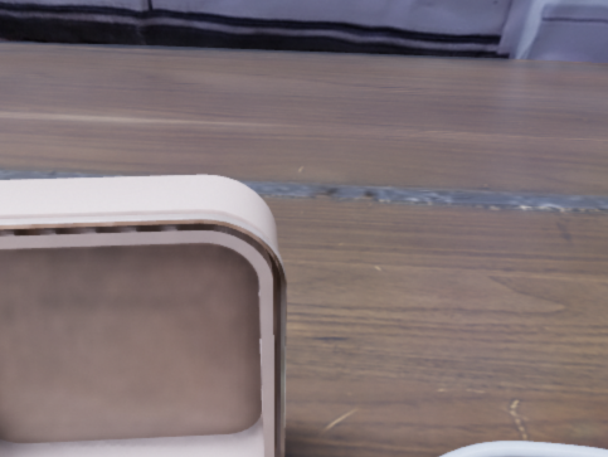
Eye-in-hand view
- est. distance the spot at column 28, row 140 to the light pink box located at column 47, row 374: 31.9 cm
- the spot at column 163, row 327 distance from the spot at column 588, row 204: 31.0 cm
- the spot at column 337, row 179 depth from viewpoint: 39.1 cm
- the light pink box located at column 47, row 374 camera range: 15.7 cm
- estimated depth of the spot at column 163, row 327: 15.2 cm
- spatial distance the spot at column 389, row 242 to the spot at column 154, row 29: 39.8 cm
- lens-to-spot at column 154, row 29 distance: 60.7 cm
